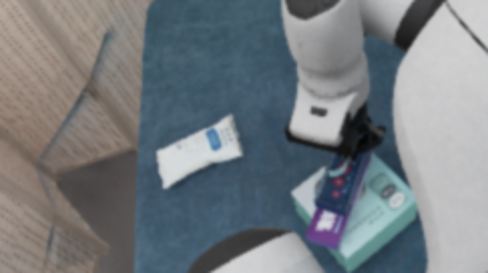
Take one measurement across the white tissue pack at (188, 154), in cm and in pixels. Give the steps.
Physical size: about 19.2 cm
Endpoints: (158, 168), (236, 135)
Size in the image = sqrt((236 - 158)^2 + (168 - 135)^2) = 85 px
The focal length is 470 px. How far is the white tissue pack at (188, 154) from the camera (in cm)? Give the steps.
Depth = focal length * physical size / size in the image = 470 * 19.2 / 85 = 106.2 cm
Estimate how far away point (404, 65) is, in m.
0.241
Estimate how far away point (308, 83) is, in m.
0.544
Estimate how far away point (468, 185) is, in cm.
20.7
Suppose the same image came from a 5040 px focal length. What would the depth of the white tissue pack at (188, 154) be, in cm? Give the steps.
Depth = focal length * physical size / size in the image = 5040 * 19.2 / 85 = 1138.4 cm
